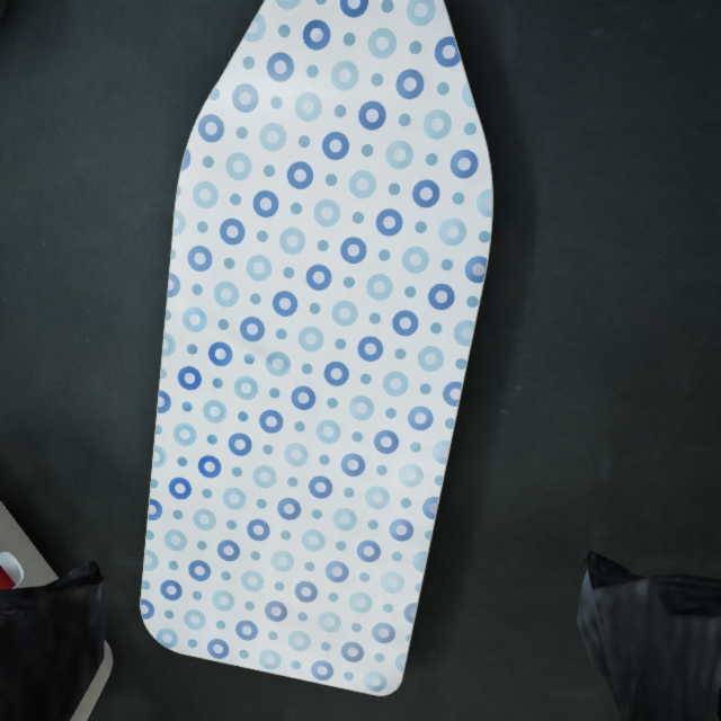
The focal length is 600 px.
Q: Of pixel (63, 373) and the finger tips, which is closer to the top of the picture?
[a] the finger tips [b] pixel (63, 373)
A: b
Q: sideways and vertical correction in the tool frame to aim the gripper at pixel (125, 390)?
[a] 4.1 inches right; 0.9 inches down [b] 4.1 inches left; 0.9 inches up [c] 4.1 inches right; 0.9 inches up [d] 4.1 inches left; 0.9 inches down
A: d
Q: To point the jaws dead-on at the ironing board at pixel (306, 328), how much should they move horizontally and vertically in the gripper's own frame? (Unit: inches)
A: 0.7 inches left; 0.5 inches up
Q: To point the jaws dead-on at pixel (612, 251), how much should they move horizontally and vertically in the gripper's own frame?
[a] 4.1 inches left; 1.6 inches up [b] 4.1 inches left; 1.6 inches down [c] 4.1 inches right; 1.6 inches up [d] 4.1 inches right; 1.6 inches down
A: c
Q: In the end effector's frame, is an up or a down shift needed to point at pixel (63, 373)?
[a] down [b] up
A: a
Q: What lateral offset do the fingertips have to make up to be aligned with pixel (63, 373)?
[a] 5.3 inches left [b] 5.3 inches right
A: a
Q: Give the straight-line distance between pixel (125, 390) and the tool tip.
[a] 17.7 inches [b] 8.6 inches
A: b
